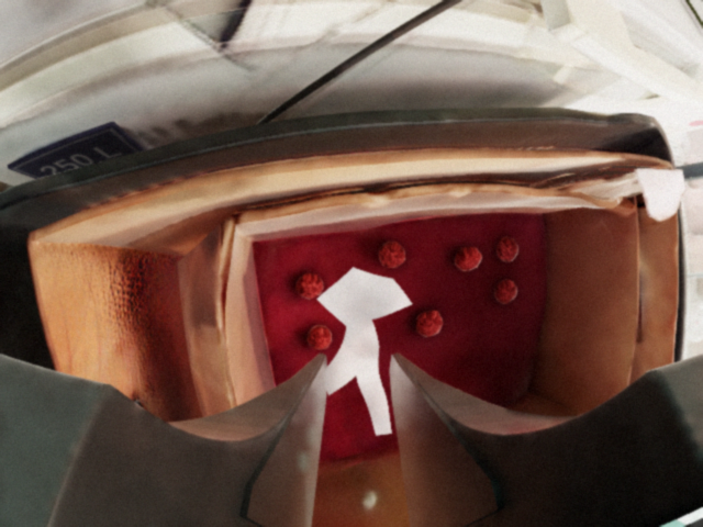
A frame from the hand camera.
Measured from the camera, the white scrap at (x=371, y=296) is 0.112 m away.
Of the spot at (x=623, y=166) and the brown cardboard box at (x=580, y=245), the one farther from the camera is the brown cardboard box at (x=580, y=245).
The distance between the lens and the spot at (x=283, y=355) is 0.343 m.
